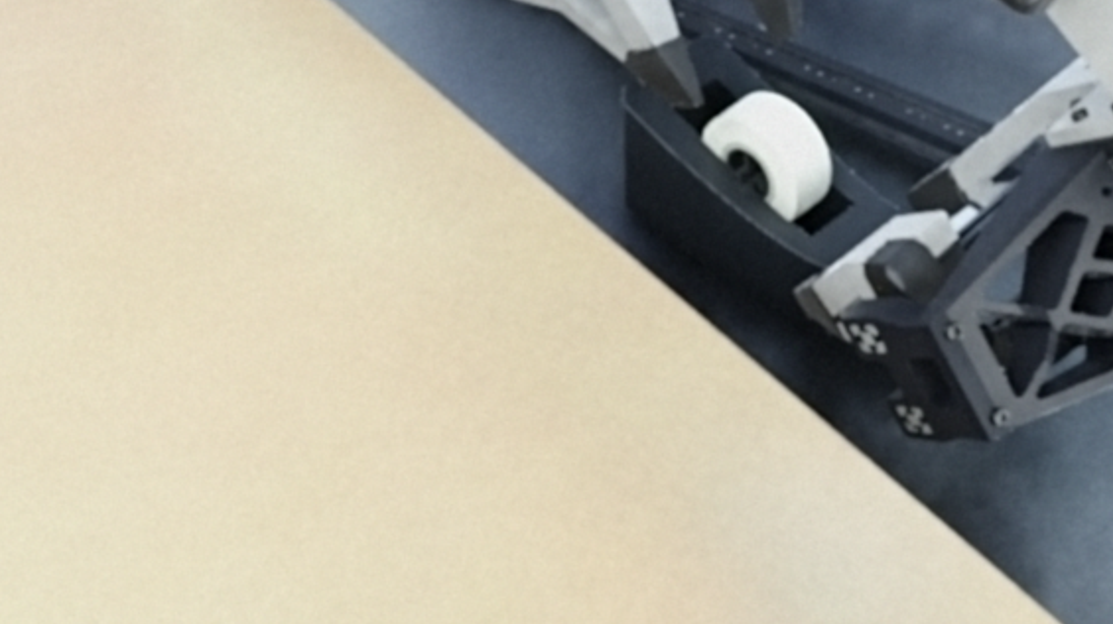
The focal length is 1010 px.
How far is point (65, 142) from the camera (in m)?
0.335
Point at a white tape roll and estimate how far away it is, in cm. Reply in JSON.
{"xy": [741, 138], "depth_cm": 39.0}
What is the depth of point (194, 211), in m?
0.307
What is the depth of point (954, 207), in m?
0.386
